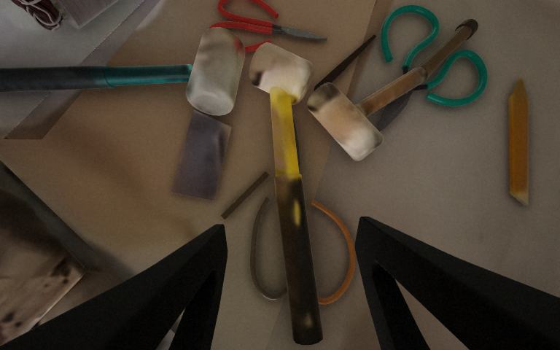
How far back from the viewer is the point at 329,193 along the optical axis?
247mm

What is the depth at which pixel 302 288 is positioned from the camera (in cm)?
19.1

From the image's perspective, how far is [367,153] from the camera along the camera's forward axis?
0.743 feet

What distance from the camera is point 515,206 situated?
250 mm

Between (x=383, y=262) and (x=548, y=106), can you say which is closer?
(x=383, y=262)

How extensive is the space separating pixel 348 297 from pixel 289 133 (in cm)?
16.9

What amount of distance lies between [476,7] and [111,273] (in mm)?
964

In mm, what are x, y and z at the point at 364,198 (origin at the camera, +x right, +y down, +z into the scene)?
(91, 26, 247)

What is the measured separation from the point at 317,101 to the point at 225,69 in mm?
99

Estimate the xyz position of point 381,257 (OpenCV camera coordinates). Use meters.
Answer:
(0.027, 0.022, 0.061)

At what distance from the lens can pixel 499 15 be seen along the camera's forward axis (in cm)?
32.7

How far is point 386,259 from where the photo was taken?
0.190 ft

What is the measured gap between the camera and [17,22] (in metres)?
0.294

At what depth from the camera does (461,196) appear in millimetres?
251

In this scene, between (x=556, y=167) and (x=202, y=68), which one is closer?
(x=202, y=68)

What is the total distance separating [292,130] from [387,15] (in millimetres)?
242

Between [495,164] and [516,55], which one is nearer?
[495,164]
